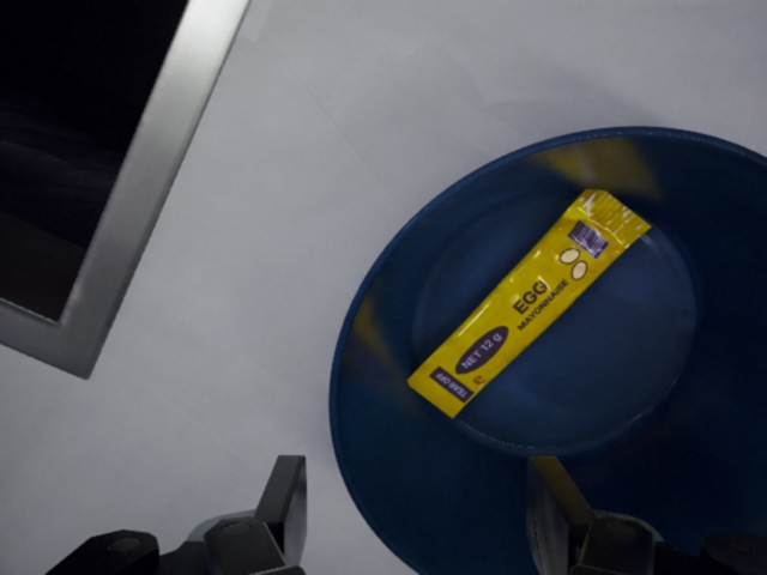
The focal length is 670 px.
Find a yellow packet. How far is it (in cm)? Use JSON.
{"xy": [557, 256], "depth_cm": 25.5}
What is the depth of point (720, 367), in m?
0.265
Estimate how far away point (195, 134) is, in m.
0.252
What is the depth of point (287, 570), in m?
0.102
